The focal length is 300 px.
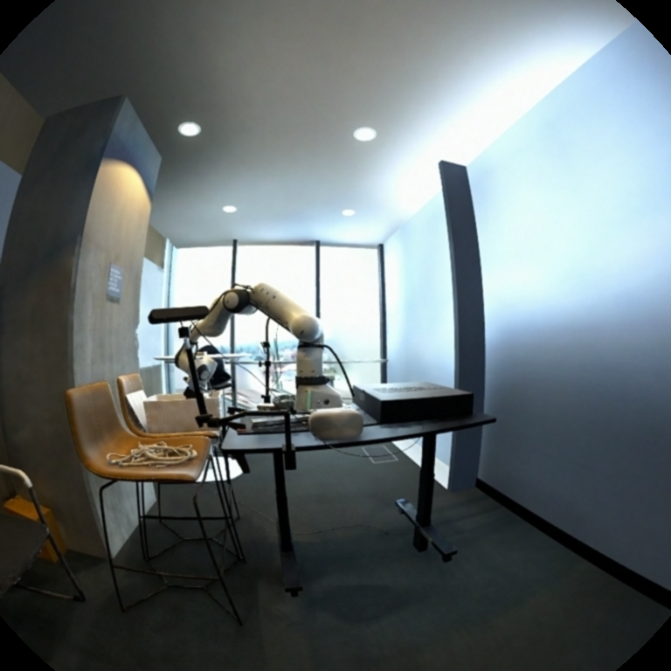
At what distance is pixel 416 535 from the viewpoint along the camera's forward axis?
1332mm

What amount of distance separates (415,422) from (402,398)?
121mm

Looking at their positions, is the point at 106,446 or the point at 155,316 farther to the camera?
the point at 106,446

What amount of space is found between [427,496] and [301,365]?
904 millimetres

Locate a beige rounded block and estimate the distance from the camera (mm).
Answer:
(336, 425), 960 mm

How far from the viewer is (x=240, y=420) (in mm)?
1178

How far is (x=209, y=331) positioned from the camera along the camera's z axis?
125.4 cm

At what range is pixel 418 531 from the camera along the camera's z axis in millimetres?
1319

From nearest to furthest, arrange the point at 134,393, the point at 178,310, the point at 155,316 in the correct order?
the point at 155,316 < the point at 178,310 < the point at 134,393

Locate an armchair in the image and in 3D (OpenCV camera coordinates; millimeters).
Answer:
[30,487], at (-1159, 579, 607)

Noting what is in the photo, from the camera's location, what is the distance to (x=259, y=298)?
1211 millimetres

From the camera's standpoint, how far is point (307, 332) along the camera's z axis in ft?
3.65

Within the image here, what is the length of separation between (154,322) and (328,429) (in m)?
0.63

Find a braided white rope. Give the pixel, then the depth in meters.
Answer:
(165,448), 0.992 meters

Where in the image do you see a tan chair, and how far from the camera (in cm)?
[98, 436], 85.6 cm

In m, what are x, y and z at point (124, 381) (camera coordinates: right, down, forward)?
(-1.008, 0.219, 1.184)

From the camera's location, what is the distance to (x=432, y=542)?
1152 mm

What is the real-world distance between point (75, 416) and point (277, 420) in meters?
0.74

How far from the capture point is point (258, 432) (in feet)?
3.36

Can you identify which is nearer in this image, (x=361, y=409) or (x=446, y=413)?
(x=446, y=413)

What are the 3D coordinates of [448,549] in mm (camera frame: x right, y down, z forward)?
(520, 981, 1074)
